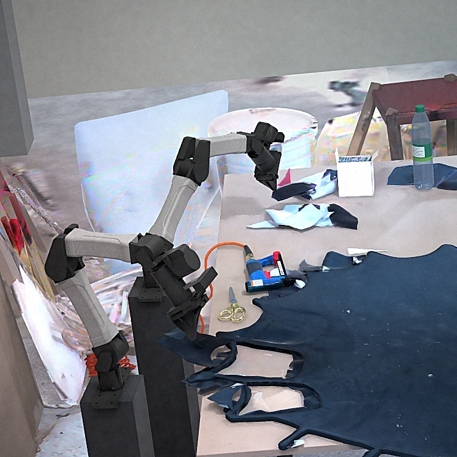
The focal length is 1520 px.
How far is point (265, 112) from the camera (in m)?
6.460
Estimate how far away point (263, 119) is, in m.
6.375
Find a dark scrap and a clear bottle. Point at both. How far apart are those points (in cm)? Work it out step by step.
Dark scrap: pixel (279, 194), depth ≈ 487.6 cm
Clear bottle: pixel (422, 176), depth ≈ 494.5 cm
Offset in the image plane ≈ 47.0 cm
Depth offset = 494.5 - 487.6 = 6.9 cm
Distance = √(offset in the image plane² + depth offset²) = √(47.0² + 6.9²) = 47.5 cm
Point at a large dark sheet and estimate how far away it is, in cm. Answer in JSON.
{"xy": [398, 405], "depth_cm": 370.6}
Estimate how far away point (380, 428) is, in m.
3.616
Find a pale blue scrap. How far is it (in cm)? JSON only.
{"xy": [301, 222], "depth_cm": 480.0}
